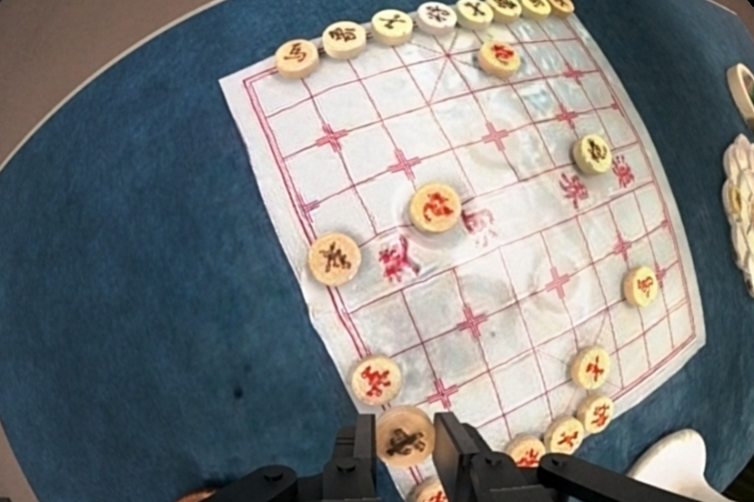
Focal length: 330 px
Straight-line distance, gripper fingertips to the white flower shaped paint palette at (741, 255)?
Measured at the fingertips, my distance to the white flower shaped paint palette at (741, 255) is 35 cm.
